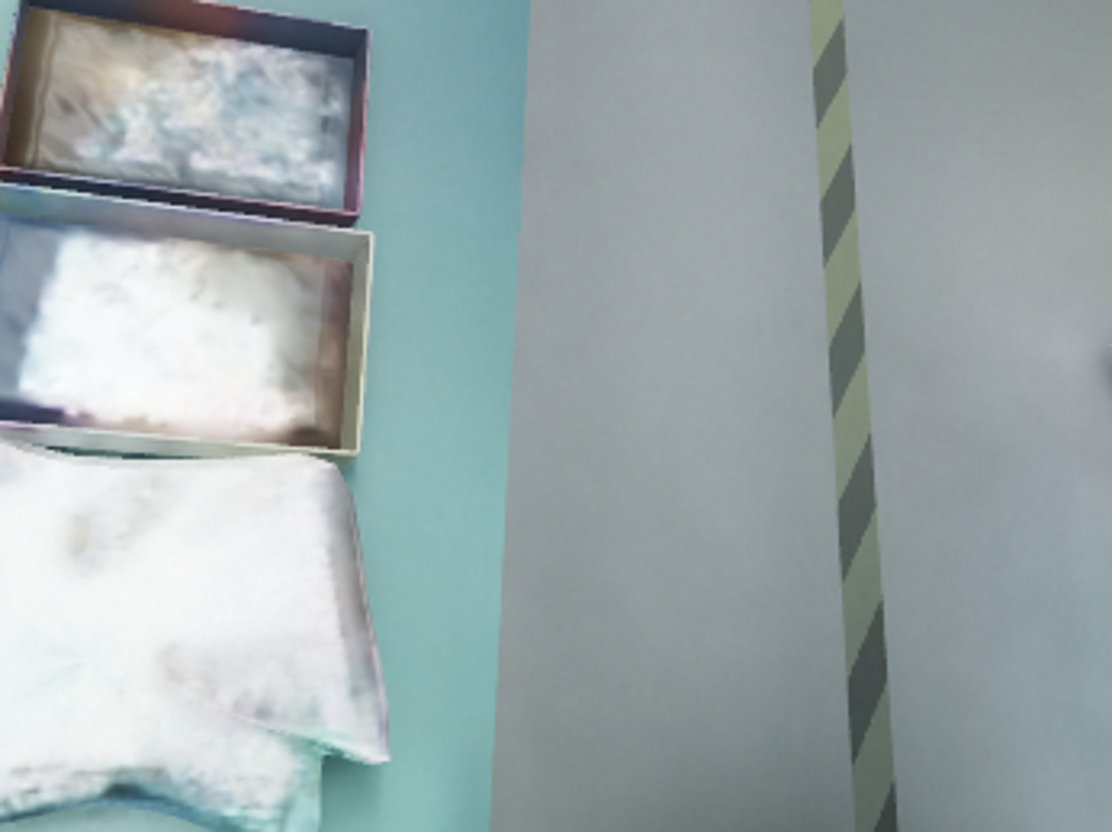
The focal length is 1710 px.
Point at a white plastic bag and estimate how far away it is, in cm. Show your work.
Location: (40, 628)
Opposite edges: (84, 809), (96, 456)
Apparent size = √((96 - 84)² + (809 - 456)²) = 353 px
Actual size ≈ 18.9 cm
Distance from the camera = focal length × actual size / apparent size = 1710 × 18.9 / 353 = 91.6 cm
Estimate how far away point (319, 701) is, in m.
0.924
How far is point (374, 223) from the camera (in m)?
1.126
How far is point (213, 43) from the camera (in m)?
1.123
